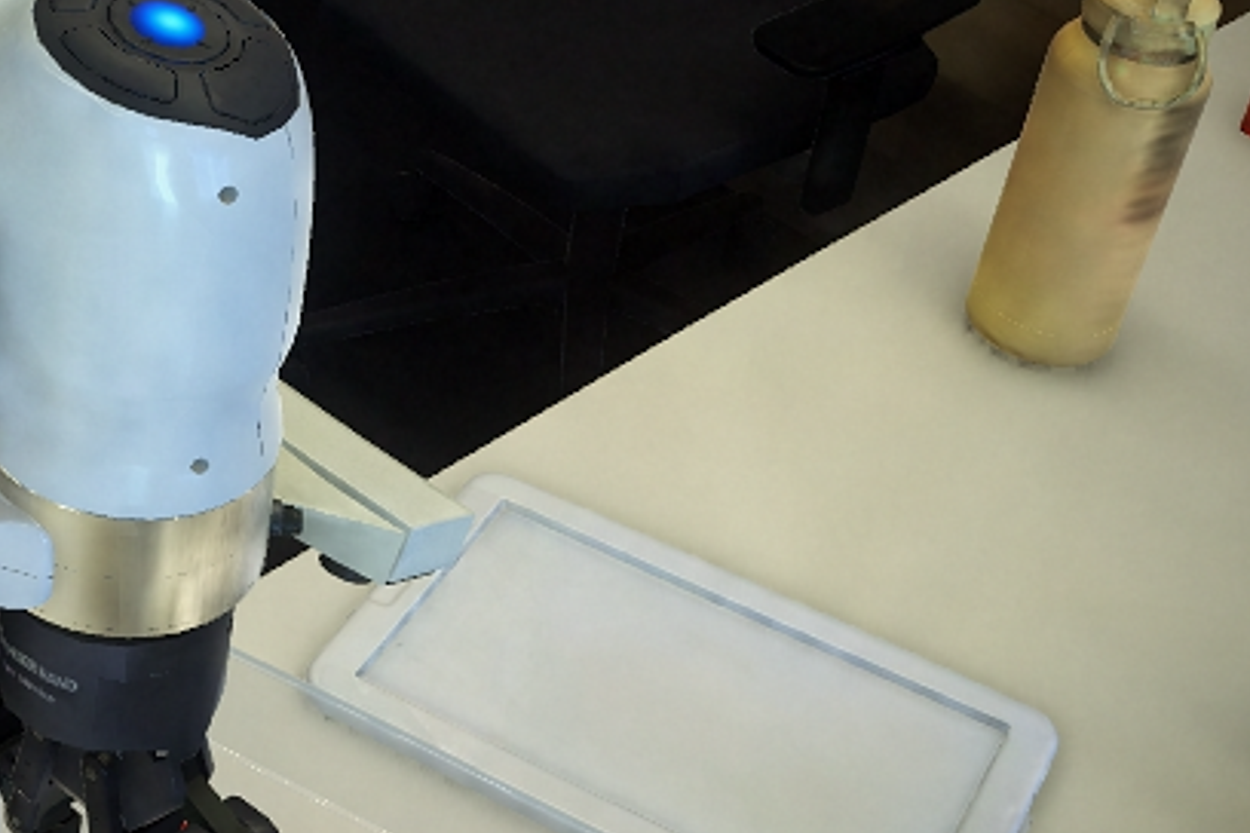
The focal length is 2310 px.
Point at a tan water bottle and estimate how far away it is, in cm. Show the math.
Position in the image: (1098, 160)
Opposite edges: (1026, 117), (1179, 176)
Span in the image = sqrt((1179 - 1026)**2 + (176 - 117)**2) = 164 px
Actual span ~ 9.1 cm
Distance = focal length * actual span / span in the image = 2310 * 9.1 / 164 = 128.2 cm
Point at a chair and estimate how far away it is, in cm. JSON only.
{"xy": [574, 65], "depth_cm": 209.7}
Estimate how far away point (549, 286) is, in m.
2.451
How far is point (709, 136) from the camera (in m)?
2.041
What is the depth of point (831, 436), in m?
1.332
